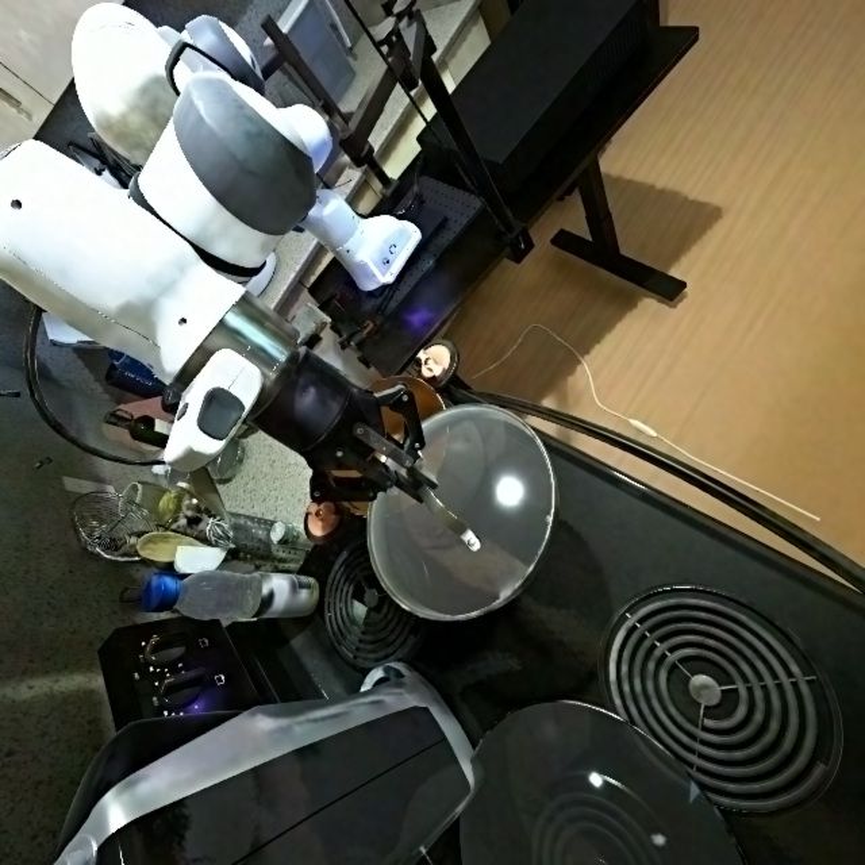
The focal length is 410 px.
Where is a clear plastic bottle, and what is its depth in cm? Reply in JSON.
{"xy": [223, 595], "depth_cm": 59.3}
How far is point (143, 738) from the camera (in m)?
0.325
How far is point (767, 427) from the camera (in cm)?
125.9
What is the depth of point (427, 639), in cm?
62.5
